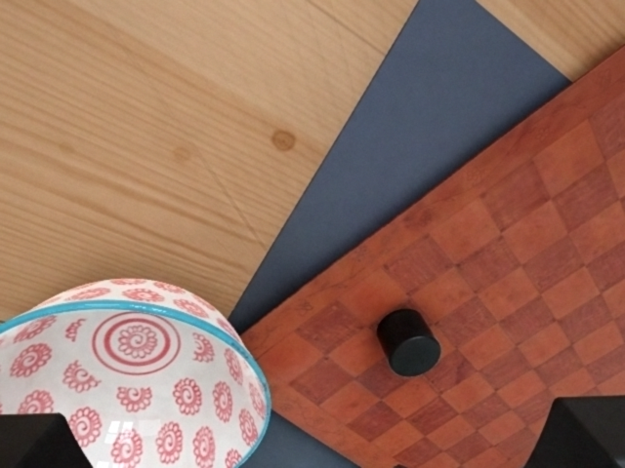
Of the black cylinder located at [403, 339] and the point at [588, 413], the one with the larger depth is the black cylinder located at [403, 339].
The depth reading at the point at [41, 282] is 7.6 inches.
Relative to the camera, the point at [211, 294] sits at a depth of 8.4 inches.
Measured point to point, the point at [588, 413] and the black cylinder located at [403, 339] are 6.7 inches apart.
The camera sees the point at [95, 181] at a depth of 6.9 inches.
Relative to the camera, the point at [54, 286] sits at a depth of 7.7 inches.
